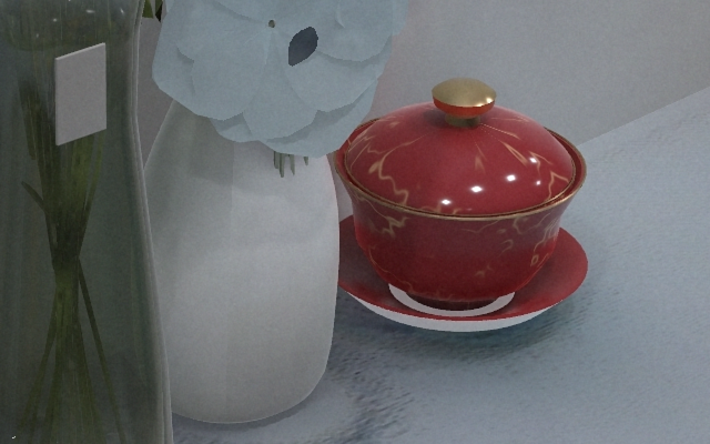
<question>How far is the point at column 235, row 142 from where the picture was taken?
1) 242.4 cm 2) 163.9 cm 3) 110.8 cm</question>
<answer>3</answer>
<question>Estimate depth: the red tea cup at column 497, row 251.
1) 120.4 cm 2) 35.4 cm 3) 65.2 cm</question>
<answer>1</answer>
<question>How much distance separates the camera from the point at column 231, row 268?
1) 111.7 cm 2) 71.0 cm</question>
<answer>1</answer>
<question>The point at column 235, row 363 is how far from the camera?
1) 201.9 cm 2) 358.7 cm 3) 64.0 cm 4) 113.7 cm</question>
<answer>4</answer>
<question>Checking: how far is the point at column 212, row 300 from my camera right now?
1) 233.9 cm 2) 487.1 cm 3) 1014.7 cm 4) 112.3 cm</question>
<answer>4</answer>
